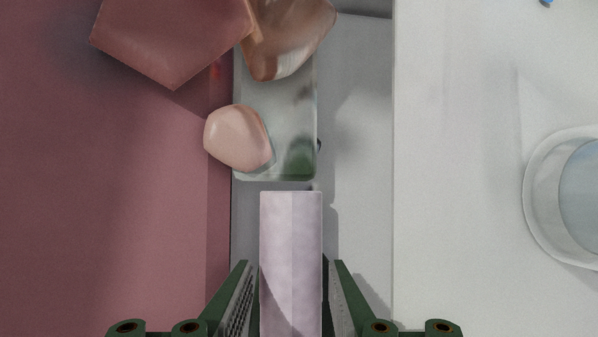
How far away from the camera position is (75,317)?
0.514 ft

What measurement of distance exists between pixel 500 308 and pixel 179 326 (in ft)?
0.484

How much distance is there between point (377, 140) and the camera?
0.807 ft

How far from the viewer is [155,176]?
6.57 inches

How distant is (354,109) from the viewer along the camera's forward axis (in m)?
0.243

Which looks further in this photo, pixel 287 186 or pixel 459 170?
pixel 287 186

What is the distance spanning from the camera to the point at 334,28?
0.796 feet

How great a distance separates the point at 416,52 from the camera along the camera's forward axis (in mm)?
153

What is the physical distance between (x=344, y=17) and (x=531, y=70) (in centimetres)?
13.2

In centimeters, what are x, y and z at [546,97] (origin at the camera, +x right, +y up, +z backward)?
(12.9, 3.7, -16.8)

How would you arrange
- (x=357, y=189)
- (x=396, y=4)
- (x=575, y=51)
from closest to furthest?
(x=396, y=4), (x=575, y=51), (x=357, y=189)

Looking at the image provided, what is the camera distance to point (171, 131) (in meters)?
0.170

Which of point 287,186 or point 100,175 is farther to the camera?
point 287,186

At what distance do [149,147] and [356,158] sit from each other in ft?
0.466

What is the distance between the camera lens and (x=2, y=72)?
155mm

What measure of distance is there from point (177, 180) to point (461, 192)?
5.62 inches

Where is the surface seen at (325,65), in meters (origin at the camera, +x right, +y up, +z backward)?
(0.020, 0.077, -0.240)
